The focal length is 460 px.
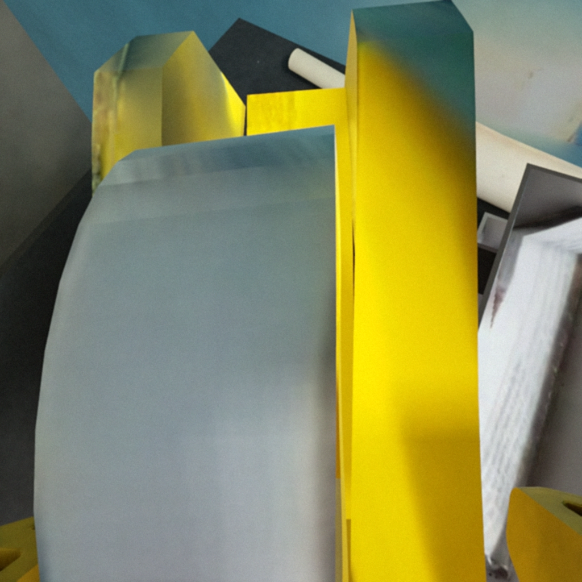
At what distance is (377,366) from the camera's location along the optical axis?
0.279ft

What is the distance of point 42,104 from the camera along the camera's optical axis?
55.82 inches

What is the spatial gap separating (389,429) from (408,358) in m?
0.01

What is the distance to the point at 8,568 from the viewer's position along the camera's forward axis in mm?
61

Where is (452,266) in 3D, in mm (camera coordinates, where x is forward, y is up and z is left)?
(86, 4, -30)

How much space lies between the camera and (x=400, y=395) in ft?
0.28

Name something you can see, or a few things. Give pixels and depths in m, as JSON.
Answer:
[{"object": "yellow tape dispenser", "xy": [219, 363], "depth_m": 0.037}]

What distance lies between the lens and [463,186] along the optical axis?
87mm

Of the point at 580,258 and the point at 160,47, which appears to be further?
the point at 580,258

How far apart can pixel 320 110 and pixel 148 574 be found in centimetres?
13.8

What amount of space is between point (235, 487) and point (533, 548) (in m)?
0.07

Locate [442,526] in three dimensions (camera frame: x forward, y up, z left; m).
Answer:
(0.080, -0.041, -0.026)

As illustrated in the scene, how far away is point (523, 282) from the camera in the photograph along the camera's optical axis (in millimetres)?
286

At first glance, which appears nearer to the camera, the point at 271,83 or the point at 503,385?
the point at 503,385

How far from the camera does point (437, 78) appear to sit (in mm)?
90

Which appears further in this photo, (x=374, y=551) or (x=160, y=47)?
(x=160, y=47)

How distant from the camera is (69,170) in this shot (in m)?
1.64

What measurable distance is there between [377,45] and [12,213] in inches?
68.19
